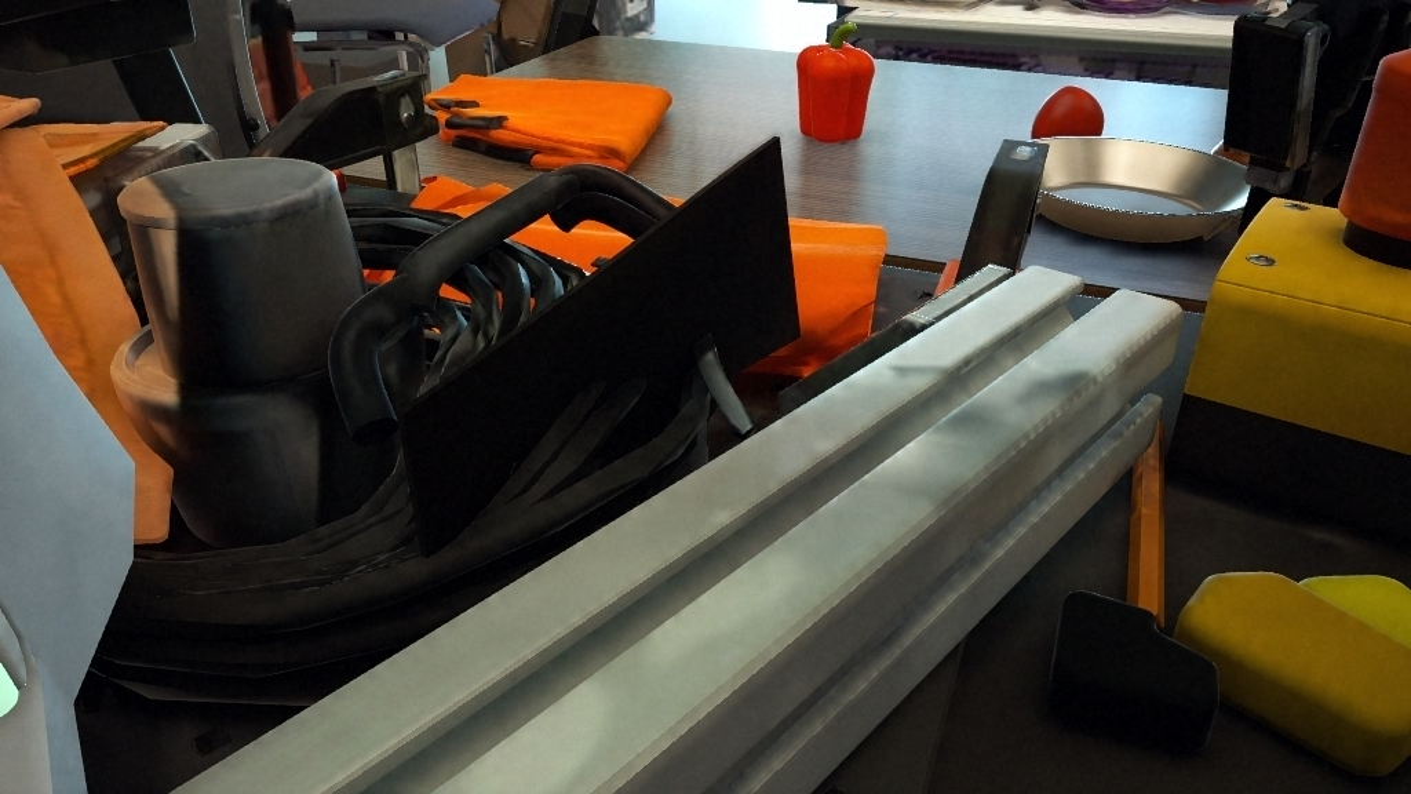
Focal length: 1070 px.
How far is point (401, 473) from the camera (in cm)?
19.5
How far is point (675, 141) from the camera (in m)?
0.70
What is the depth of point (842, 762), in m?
0.18
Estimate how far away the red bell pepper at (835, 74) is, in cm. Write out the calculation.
Physical size ≈ 6.7 cm
Edges: (833, 33), (839, 141)
Size in pixels = √((839 − 833)² + (141 − 33)²) = 108 px
Distance from the camera = focal length × physical size / size in pixels = 1070 × 6.7 / 108 = 66.4 cm
